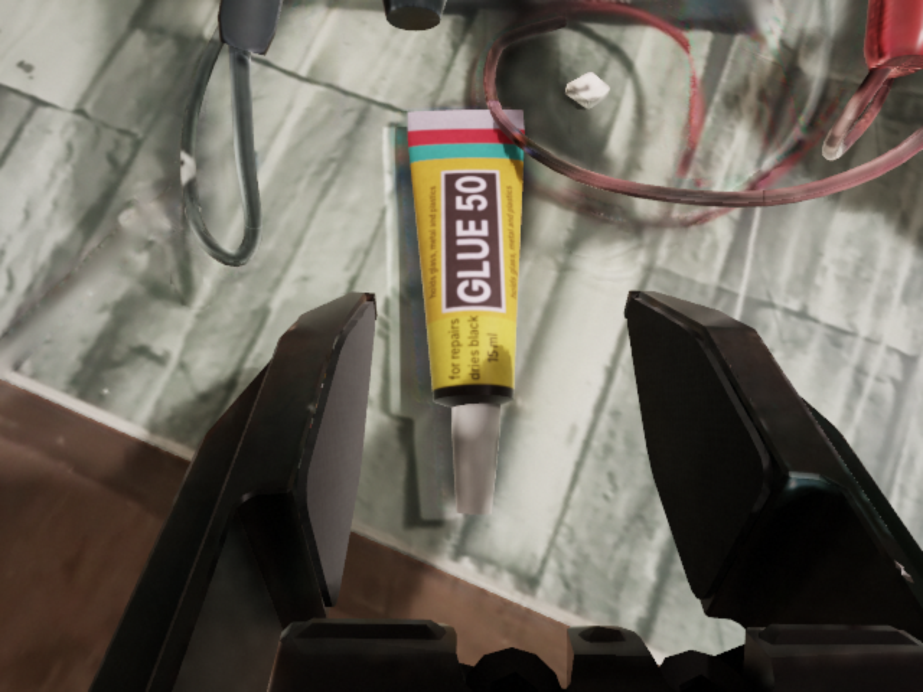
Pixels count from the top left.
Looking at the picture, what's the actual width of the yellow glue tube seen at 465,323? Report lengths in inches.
1.0 in
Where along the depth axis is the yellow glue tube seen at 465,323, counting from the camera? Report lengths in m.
0.138 m
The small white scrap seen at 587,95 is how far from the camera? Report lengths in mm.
165 mm
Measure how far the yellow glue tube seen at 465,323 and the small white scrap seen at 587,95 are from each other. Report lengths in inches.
3.1 in
